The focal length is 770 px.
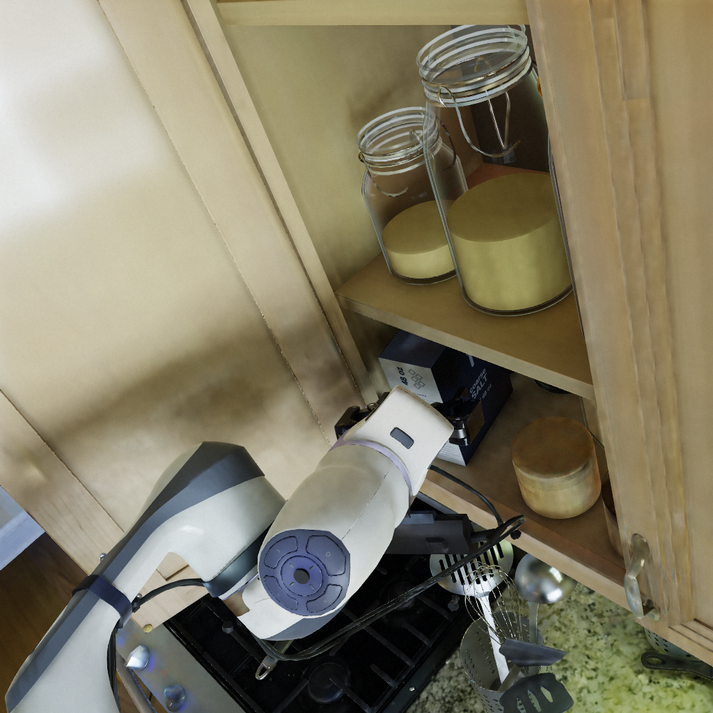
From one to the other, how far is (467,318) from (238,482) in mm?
267

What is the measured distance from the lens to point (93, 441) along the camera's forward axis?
0.754m

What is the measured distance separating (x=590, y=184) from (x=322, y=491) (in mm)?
302

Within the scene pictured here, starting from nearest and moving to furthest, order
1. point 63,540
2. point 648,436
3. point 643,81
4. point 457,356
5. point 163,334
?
1. point 643,81
2. point 648,436
3. point 163,334
4. point 63,540
5. point 457,356

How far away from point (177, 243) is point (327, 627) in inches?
38.13

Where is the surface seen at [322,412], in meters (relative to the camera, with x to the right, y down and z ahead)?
(-0.038, 0.063, 0.865)

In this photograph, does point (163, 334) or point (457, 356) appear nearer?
point (163, 334)

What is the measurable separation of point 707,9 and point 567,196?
5.00 inches

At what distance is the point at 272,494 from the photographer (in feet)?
2.133

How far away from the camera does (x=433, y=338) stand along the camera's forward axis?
0.751m

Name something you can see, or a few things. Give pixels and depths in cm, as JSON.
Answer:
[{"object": "round tan container", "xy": [549, 473], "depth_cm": 78.6}, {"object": "dark grey spatula", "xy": [522, 650], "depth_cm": 100.1}, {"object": "stove grate", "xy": [440, 628], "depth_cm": 132.6}]

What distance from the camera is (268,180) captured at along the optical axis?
2.329 ft

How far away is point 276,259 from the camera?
0.745 meters

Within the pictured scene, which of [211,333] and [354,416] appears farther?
[354,416]

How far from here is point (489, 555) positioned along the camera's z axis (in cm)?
113.1

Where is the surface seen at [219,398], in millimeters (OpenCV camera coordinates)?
(-143, 44, 798)

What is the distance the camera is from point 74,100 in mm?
603

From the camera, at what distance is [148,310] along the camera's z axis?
715 millimetres
